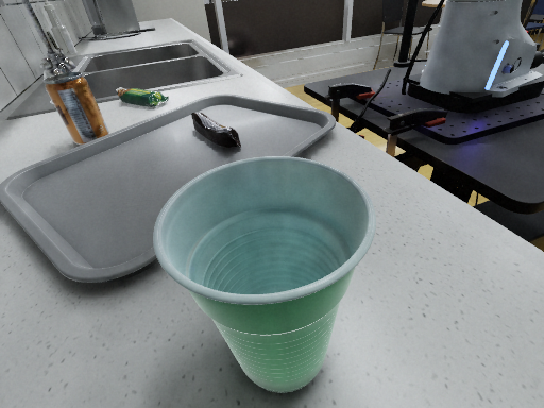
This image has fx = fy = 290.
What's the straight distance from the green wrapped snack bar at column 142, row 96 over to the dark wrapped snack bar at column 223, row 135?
32.0 cm
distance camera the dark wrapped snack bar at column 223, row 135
41.6 cm
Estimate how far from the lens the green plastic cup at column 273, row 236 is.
18.4 cm
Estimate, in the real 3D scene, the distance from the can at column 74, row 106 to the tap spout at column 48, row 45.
69.2 cm
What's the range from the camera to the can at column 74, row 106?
45.1 cm
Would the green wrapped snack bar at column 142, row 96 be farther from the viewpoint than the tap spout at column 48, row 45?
Nope
